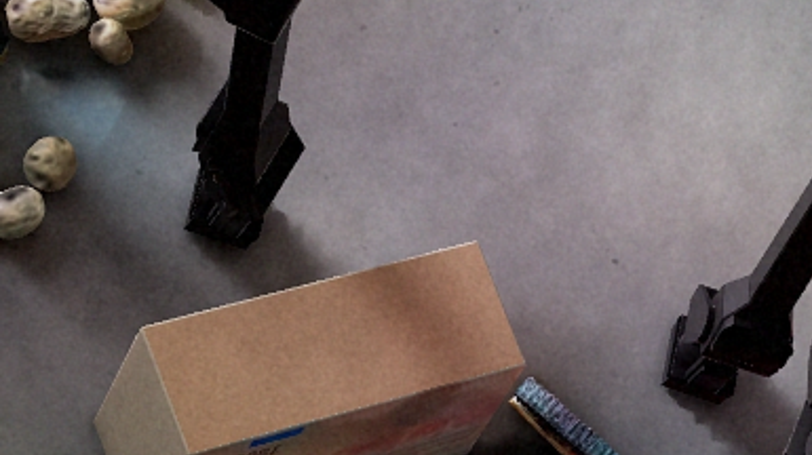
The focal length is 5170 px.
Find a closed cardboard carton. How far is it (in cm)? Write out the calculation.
Location: (357, 373)
Edge pixels: (103, 447), (512, 332)
Span in the image = sqrt((512 - 103)**2 + (447 - 332)**2) = 425 px
Real span ~ 36.6 cm
Distance from the camera = focal length * real span / span in the image = 5170 * 36.6 / 425 = 445.2 cm
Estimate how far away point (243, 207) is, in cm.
449.3
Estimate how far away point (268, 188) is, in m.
4.51
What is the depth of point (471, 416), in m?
4.52
